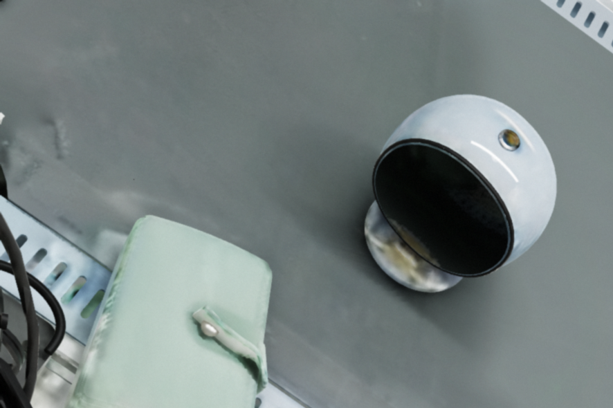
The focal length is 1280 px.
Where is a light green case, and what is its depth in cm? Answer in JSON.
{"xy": [179, 322], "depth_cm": 56.2}
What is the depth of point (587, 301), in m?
0.714
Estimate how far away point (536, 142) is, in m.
0.608
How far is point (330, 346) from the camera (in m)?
0.630
